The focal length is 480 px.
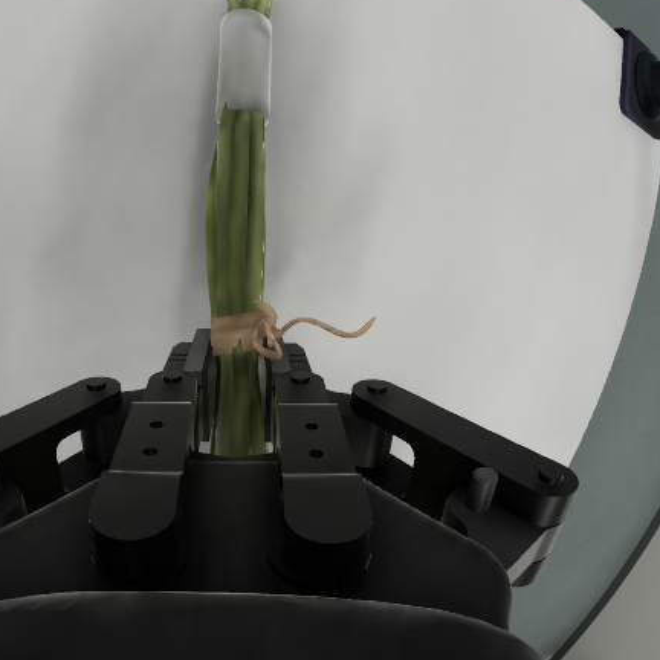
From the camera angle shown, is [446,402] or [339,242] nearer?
[339,242]

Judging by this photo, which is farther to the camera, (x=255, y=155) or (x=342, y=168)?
(x=342, y=168)

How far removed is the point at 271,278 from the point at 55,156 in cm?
10.3

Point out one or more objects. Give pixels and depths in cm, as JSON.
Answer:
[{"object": "black desk mount", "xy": [640, 93], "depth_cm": 27.0}]

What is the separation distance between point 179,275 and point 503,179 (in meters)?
0.179

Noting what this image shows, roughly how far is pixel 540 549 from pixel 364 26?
0.204 meters

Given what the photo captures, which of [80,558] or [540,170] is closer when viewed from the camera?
[80,558]

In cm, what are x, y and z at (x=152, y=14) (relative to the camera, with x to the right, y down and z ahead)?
(-6.4, -12.0, 14.4)

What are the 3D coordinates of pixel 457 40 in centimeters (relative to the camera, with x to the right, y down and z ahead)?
(7.1, -14.1, 20.4)

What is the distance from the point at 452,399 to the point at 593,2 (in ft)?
5.508

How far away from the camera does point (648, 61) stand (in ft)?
0.857

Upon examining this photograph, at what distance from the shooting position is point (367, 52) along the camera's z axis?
0.613ft

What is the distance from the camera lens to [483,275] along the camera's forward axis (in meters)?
0.258

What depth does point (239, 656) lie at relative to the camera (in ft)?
0.077

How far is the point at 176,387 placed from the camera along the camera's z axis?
0.108 m

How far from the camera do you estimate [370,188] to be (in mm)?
210

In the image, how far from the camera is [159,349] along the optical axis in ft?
0.632

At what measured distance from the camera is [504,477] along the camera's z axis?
83 millimetres
